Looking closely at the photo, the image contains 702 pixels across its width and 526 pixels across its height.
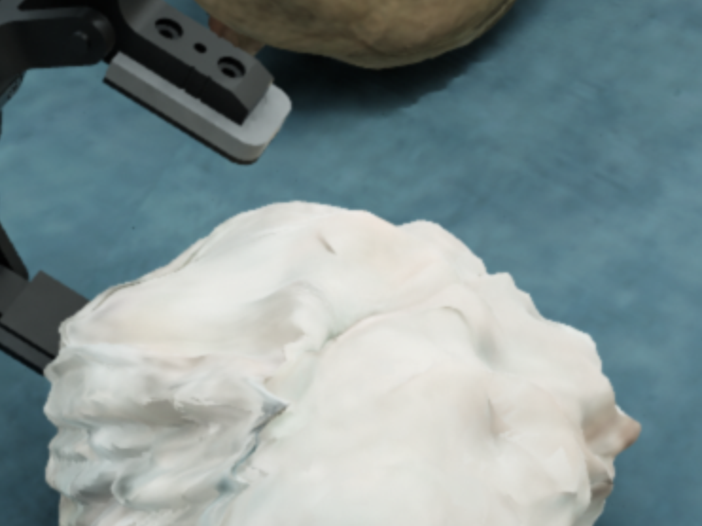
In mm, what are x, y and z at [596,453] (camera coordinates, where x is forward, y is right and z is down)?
(466, 55, 43)

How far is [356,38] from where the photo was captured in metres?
0.643

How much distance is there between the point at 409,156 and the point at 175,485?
0.800 ft

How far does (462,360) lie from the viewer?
0.447m

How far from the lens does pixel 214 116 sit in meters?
0.447

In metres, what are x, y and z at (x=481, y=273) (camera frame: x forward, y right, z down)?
(0.479, 0.030, 0.002)

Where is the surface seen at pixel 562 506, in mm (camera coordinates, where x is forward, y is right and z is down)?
(439, 45, 52)

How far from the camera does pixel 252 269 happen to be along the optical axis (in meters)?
0.474

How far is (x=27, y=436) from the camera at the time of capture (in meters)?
0.548

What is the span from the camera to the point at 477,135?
0.652 metres

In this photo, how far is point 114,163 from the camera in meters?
0.652

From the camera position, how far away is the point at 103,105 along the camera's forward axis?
0.680 meters

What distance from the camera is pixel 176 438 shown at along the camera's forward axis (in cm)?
42.8

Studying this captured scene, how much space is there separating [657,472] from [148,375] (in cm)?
14.8
